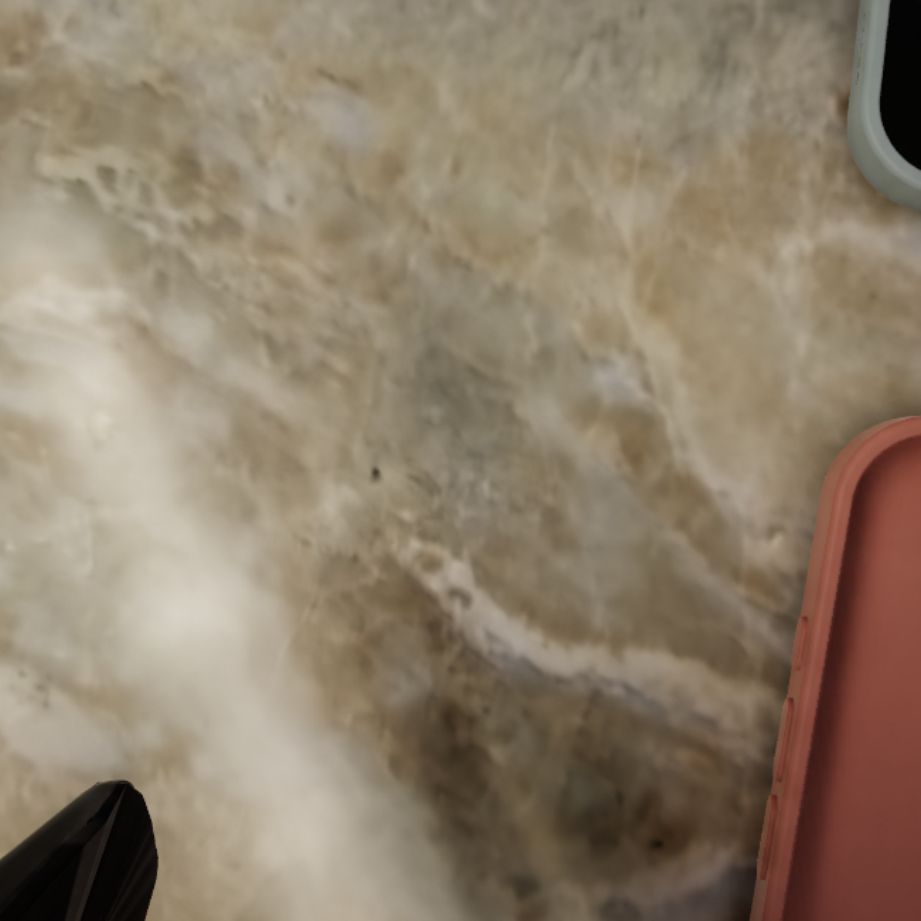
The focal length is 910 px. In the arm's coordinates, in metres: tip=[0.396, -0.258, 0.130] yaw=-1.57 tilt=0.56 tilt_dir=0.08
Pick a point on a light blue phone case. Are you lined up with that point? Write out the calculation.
Light blue phone case: at (889, 176)
Where the gripper would land: (566, 723)
Error right in the image ~ 0.046 m
Error up in the image ~ 0.083 m
Image right, in the arm's axes = (cos(yaw), sin(yaw)) = (cos(-1.57), sin(-1.57)) = (0.001, -1.000)
Image up, in the arm's axes = (-sin(yaw), cos(yaw)) = (1.000, 0.001)
Move = error right * image right + error up * image up = 0.046 * (0.001, -1.000) + 0.083 * (1.000, 0.001) = (0.083, -0.046) m
Target = tip + move = (0.396, -0.258) + (0.083, -0.046) = (0.479, -0.304) m
Distance to move = sqrt(0.083**2 + (-0.046)**2) = 0.095 m
Lined up (within 0.02 m)? 0.095 >= 0.02, so no
